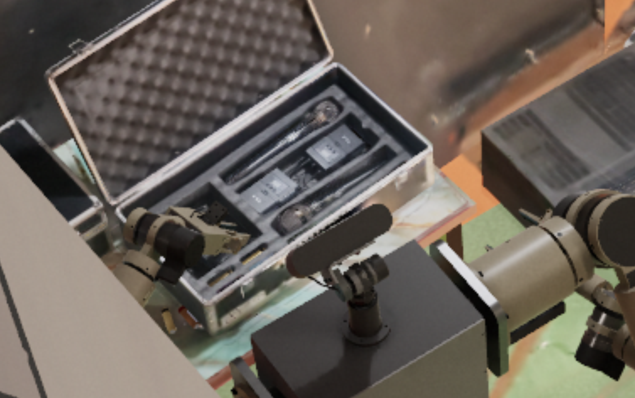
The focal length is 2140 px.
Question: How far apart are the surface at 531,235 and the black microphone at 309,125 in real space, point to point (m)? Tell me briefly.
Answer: Around 0.79 meters.

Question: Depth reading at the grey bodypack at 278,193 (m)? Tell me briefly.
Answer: Looks like 3.77 meters.

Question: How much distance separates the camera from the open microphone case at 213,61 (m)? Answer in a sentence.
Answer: It's roughly 3.75 meters from the lens.

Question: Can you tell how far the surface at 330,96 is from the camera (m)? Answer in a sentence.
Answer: I'd say 3.89 meters.

